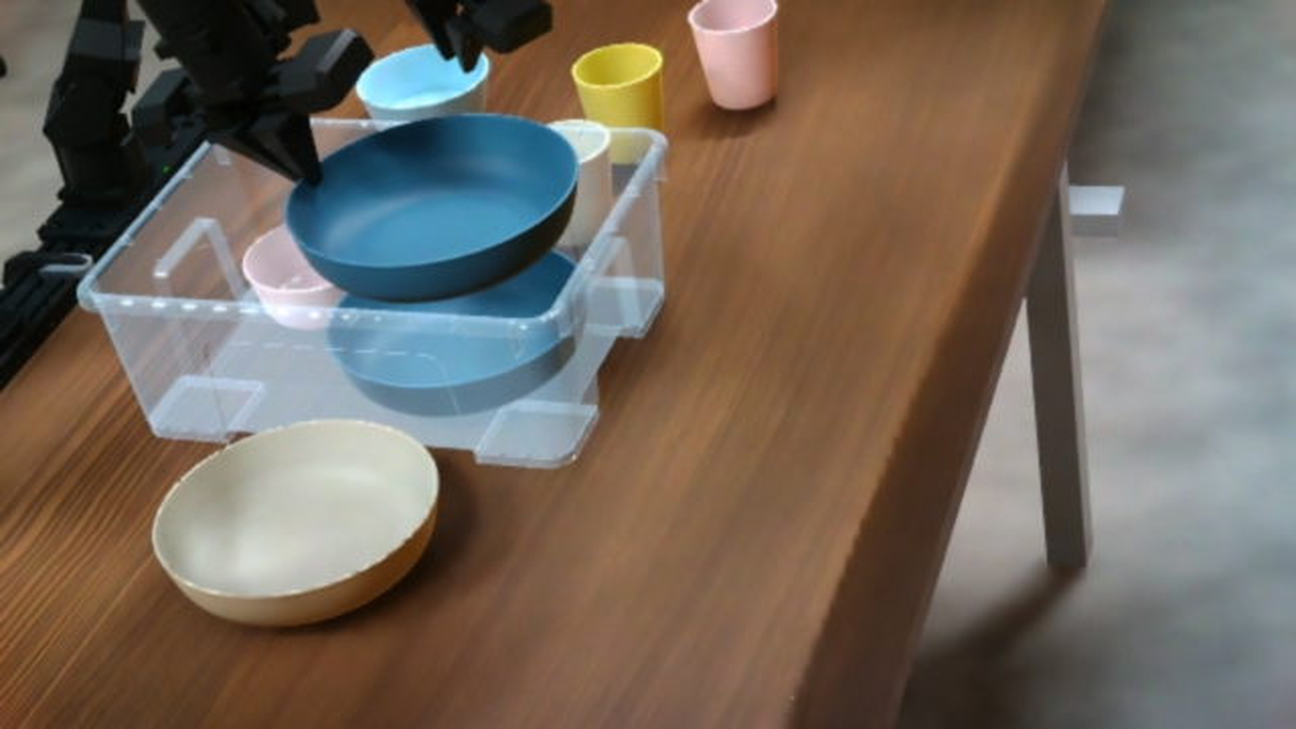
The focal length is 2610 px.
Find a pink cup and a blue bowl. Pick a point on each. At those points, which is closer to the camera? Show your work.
Pink cup: pixel (740, 49), depth: about 224.6 cm
Blue bowl: pixel (416, 237), depth: about 179.7 cm
Depths: 179.7 < 224.6
Closer: blue bowl
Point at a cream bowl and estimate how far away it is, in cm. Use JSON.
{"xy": [314, 551], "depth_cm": 184.0}
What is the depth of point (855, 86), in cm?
230.0
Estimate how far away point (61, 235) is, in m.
2.238
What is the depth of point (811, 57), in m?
2.357
